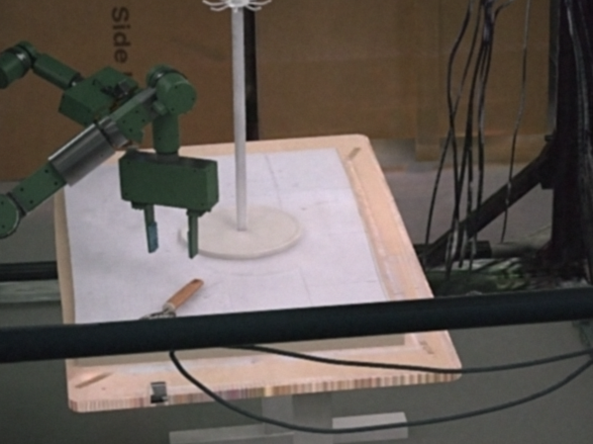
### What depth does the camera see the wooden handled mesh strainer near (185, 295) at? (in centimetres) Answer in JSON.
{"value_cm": 364}

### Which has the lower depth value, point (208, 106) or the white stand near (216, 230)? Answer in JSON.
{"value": "white stand near (216, 230)"}

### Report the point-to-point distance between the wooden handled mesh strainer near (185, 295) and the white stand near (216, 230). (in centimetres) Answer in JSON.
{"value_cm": 26}

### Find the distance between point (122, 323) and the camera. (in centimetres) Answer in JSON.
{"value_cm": 276}

